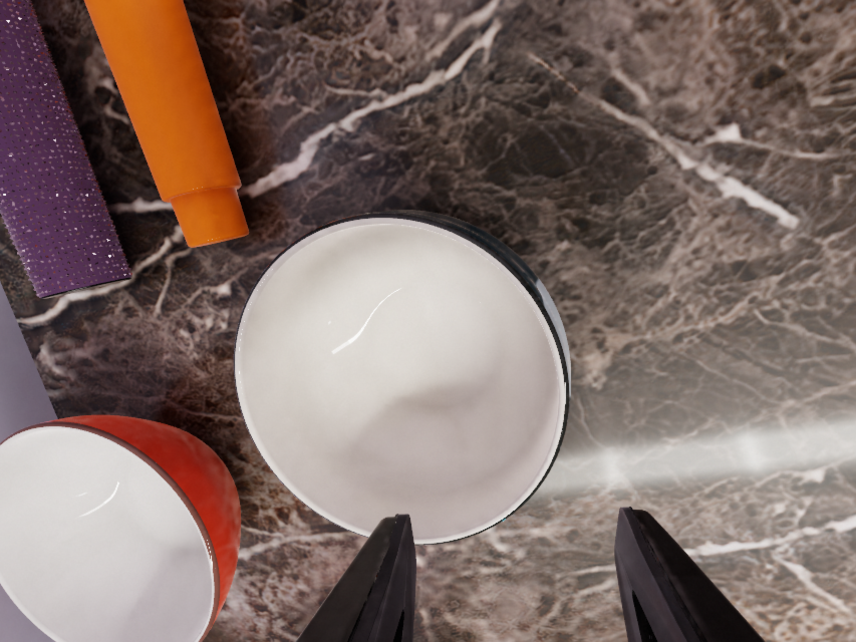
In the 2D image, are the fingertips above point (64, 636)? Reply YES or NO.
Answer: YES
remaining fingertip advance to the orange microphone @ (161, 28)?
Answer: about 14.0 cm
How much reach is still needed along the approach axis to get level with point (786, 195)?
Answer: about 11.7 cm
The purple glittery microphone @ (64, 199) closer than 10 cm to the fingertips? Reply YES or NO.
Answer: NO
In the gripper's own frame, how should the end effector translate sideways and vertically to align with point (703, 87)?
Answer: 7.2 cm to the right, 7.3 cm up
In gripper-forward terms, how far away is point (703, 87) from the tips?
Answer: about 13.2 cm
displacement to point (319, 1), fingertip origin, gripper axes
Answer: 7.3 cm to the left, 10.2 cm up, 16.4 cm forward
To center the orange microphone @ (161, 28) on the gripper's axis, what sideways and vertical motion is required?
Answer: 12.6 cm to the left, 9.2 cm up
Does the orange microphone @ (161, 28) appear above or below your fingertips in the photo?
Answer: above
